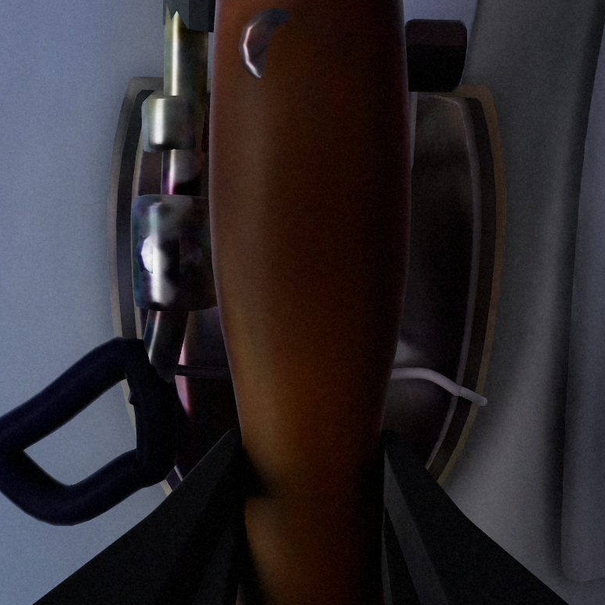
Which is nearer in depth, the point at [255, 85] or the point at [581, 179]? The point at [255, 85].
From this vantage point, how far off is the point at [387, 340]? Around 8.9 cm.
What depth would a depth sensor at the camera report for the point at [403, 387]? Around 15.9 cm.
